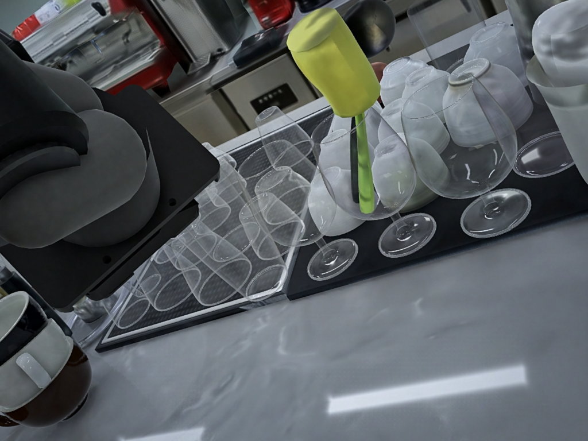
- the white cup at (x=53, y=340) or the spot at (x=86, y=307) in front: The white cup at (x=53, y=340).
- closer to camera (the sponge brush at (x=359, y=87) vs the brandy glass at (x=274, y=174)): The sponge brush.
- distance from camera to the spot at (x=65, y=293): 265 mm.
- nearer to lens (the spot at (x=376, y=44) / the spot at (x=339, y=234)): The spot at (x=376, y=44).
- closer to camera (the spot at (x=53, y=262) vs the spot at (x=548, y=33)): The spot at (x=53, y=262).
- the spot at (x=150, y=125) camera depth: 295 mm.
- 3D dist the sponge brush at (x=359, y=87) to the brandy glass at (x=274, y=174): 120 mm.
